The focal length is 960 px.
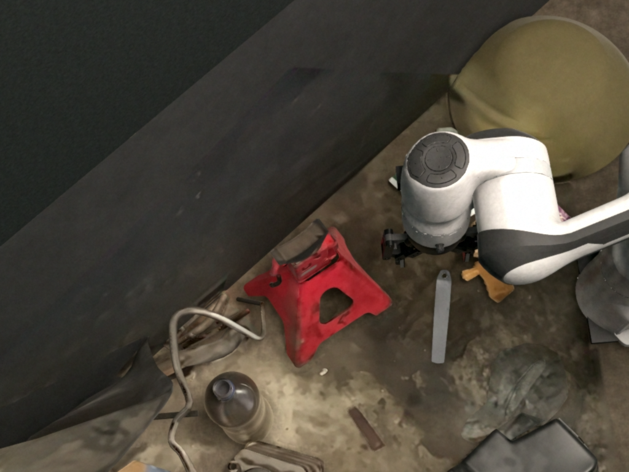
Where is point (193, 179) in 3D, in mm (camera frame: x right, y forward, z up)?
(-167, 1335, 78)

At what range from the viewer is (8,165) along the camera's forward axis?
39.85 inches

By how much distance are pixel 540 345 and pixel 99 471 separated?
76.4 cm

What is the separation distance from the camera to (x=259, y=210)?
157.6cm

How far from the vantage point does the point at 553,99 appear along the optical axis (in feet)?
5.416

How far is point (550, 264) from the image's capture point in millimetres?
1088

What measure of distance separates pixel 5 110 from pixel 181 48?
22.8 centimetres

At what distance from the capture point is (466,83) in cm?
176.2

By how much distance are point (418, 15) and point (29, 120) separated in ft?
2.340

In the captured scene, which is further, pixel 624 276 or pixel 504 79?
pixel 504 79

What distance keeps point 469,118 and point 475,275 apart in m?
0.291

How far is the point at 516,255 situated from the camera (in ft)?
3.535

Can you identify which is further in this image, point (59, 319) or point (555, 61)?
point (555, 61)

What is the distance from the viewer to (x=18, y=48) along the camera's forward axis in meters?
0.897

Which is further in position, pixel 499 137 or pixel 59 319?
pixel 59 319

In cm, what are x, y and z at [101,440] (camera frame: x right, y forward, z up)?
(-28.0, 126.6, -26.8)

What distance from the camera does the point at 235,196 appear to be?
57.92 inches
